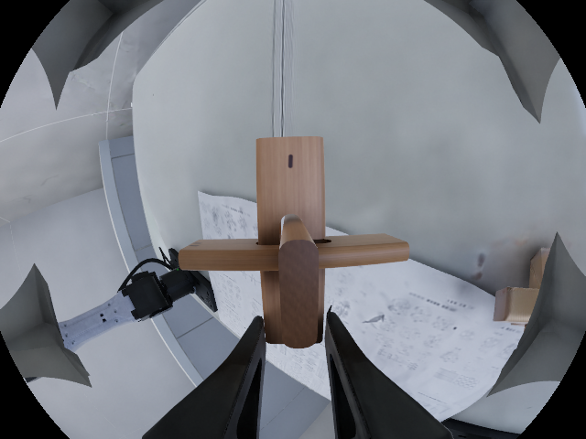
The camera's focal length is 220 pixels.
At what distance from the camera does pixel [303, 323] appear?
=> 0.046 m
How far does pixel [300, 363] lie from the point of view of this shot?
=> 0.267 m
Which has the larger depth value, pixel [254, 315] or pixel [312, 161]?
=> pixel [254, 315]
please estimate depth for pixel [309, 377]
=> 0.271 m
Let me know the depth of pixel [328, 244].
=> 0.083 m
